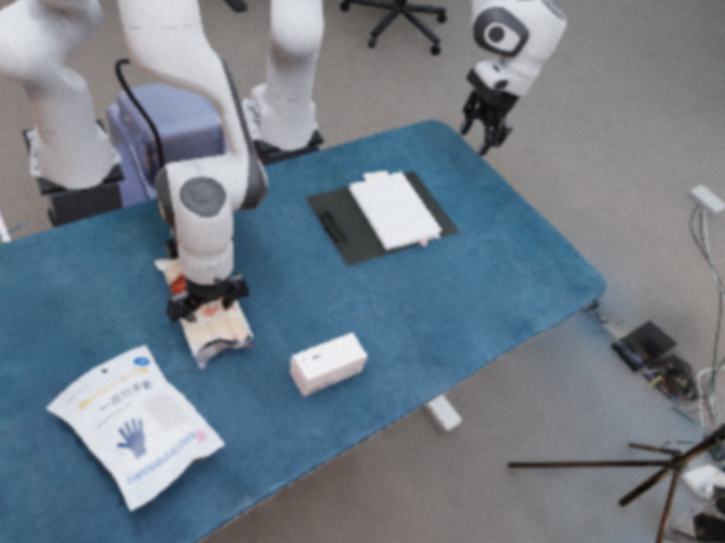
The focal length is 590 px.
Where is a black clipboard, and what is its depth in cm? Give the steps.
Location: (341, 214)
Edge pixels: (308, 195), (384, 255)
Size in the image = √((384 − 308)² + (255 − 195)²) = 97 px
True size ≈ 24.2 cm
Depth = focal length × true size ÷ size in the image = 590 × 24.2 ÷ 97 = 147.2 cm
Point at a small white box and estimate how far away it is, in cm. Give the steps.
Location: (325, 371)
Edge pixels: (294, 378), (361, 348)
Size in the image = √((361 − 294)² + (378 − 348)²) = 73 px
True size ≈ 13.7 cm
Depth = focal length × true size ÷ size in the image = 590 × 13.7 ÷ 73 = 110.7 cm
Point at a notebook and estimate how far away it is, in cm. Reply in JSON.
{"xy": [391, 207], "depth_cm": 144.5}
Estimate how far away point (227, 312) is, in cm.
115.6
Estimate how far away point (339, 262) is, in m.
1.330
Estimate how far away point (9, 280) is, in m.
1.133
